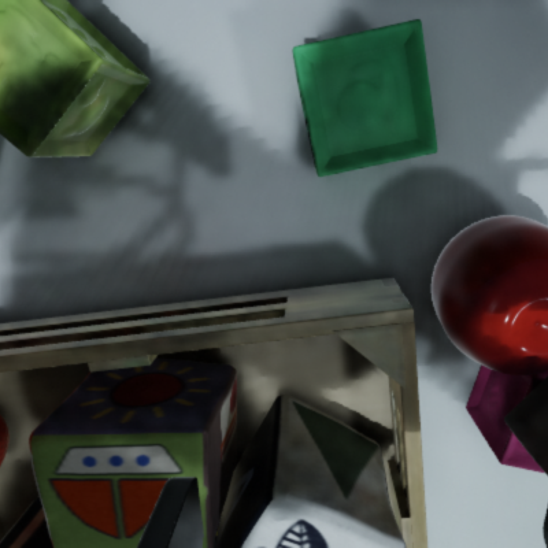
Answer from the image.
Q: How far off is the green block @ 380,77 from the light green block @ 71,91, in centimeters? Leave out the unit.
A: 12.9
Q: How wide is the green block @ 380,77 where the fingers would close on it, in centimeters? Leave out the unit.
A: 5.4
